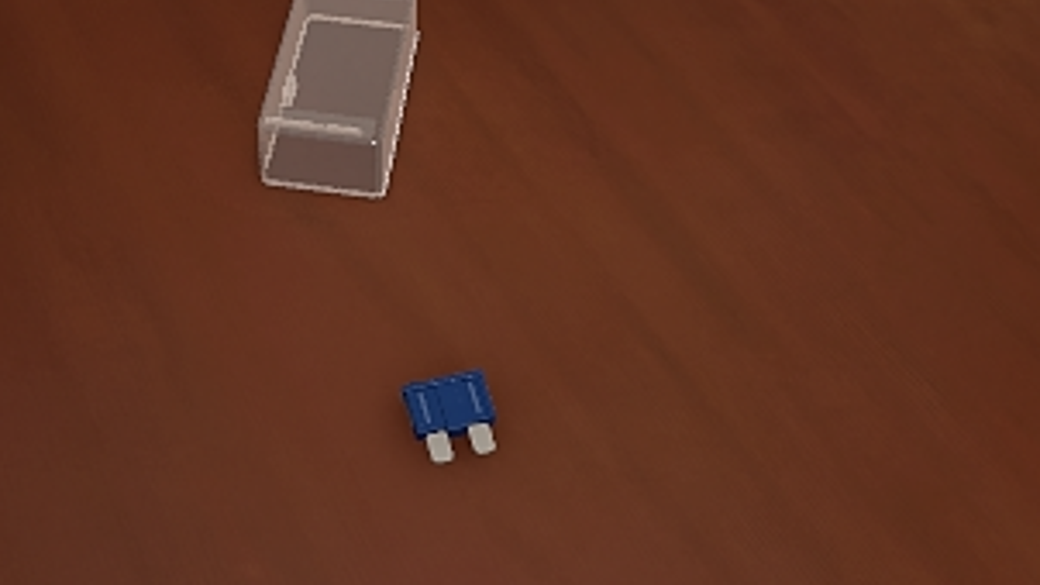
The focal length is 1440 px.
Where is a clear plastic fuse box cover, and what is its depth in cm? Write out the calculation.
Location: (352, 91)
Endpoints: (275, 67), (405, 93)
Apparent size = √((405 - 275)² + (93 - 67)²) = 133 px
Physical size ≈ 3.4 cm
Depth = focal length × physical size / apparent size = 1440 × 3.4 / 133 = 36.8 cm
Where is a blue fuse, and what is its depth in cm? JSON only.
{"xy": [435, 397], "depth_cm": 32.3}
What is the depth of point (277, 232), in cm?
35.8
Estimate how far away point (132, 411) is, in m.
0.326
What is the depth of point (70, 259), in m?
0.354
